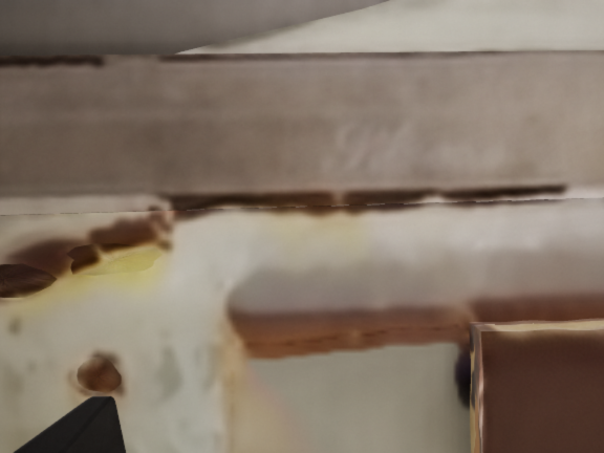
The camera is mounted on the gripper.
1. How would you describe where point 77,46 is, relative to the fingers, on all three gripper axes? (Unit: mm) Just the number. Positive means right and up and forward.
(-70, +15, +114)
2. What's the sideways correction so the jaws line up with point 570,272? (Unit: mm) Just the number. Positive means right.
+46
3. Tell me the along-axis distance from the gripper's tips to point 570,272. (Unit: mm) Just the number.
83
